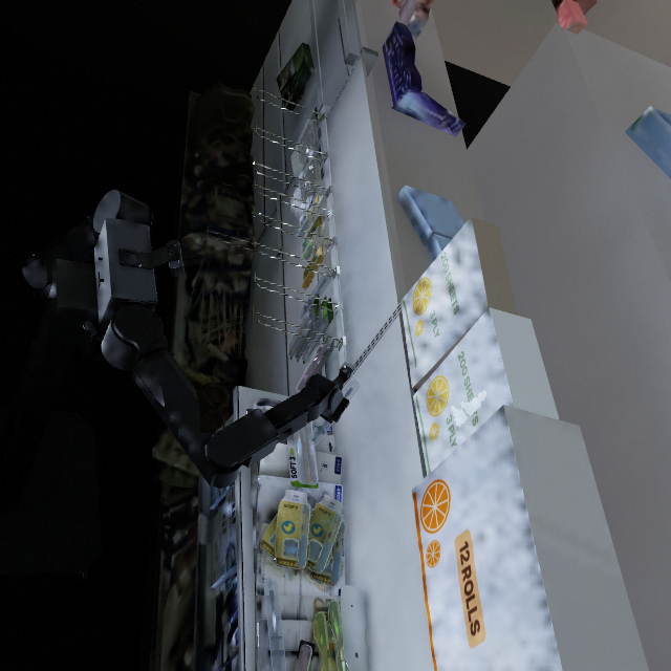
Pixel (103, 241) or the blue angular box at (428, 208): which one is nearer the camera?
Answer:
Pixel (103, 241)
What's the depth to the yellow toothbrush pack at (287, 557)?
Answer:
2.13 m
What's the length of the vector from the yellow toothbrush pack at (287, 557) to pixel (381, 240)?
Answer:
0.93 m
